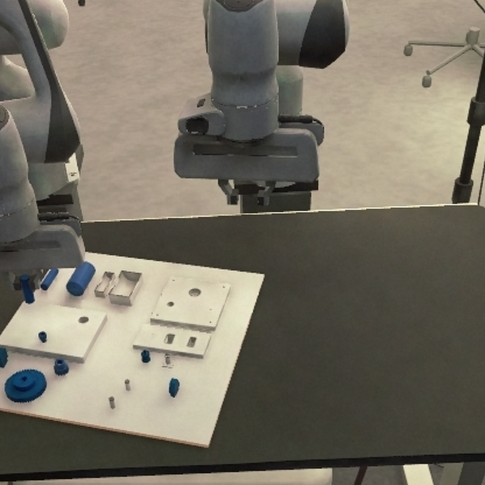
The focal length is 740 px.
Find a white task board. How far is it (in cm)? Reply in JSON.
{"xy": [100, 382], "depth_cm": 111.9}
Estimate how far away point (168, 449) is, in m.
1.027
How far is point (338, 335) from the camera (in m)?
1.181
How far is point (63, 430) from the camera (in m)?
1.061
